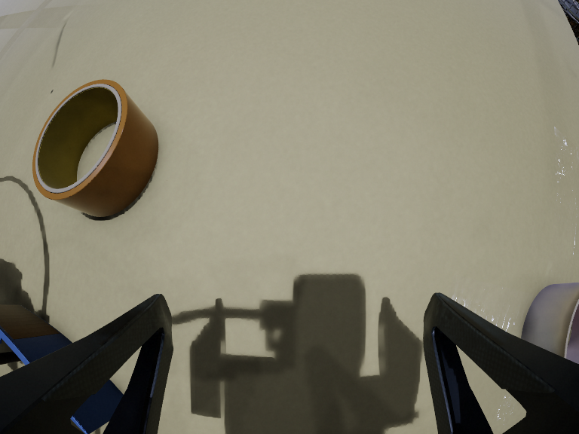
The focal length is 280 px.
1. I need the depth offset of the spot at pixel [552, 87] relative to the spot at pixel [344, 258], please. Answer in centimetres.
Around 3.5 cm.
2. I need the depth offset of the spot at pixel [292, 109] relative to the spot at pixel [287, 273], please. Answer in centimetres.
Around 2.5 cm.
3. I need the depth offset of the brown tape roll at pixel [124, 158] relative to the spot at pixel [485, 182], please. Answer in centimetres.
Around -3.0 cm.
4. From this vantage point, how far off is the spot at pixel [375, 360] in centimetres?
Around 15.2 cm.
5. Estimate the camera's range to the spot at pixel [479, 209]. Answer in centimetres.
Around 17.1 cm.
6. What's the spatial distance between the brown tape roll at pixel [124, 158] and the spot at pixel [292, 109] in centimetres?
Around 12.0 cm.
